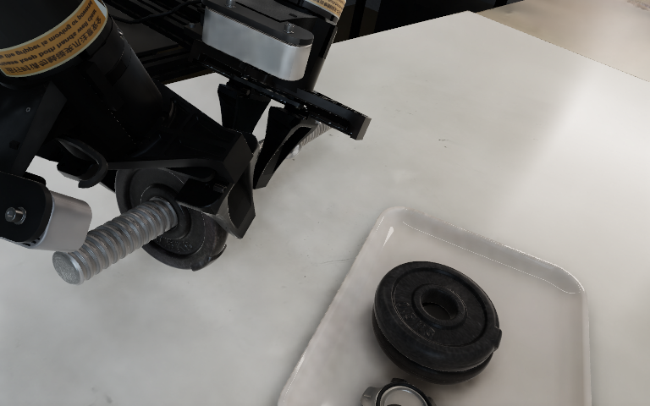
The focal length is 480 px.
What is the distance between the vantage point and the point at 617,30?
1223 millimetres

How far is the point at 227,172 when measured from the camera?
241 mm

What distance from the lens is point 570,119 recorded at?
0.737 m

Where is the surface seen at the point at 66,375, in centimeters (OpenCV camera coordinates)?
(-16.3, 10.9, 29.9)

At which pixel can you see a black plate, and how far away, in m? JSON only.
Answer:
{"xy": [412, 326], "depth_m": 0.333}

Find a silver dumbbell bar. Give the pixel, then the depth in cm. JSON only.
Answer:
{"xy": [142, 220], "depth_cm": 30.1}

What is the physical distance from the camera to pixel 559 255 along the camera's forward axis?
47.5cm

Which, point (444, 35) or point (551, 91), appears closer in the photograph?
point (551, 91)

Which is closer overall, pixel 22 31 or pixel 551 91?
pixel 22 31

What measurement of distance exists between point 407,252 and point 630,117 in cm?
58.6

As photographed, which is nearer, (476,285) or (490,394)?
(490,394)

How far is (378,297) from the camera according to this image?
34.9 centimetres

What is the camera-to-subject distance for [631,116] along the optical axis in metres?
0.790

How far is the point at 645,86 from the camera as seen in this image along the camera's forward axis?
0.919 metres

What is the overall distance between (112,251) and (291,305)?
144 millimetres

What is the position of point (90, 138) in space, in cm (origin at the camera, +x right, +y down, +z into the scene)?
(-11.7, -3.2, 23.7)

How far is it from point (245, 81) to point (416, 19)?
1.772m

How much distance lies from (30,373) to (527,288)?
388 mm

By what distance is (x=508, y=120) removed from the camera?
0.697 metres

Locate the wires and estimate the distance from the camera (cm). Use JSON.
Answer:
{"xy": [177, 8], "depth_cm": 75.5}
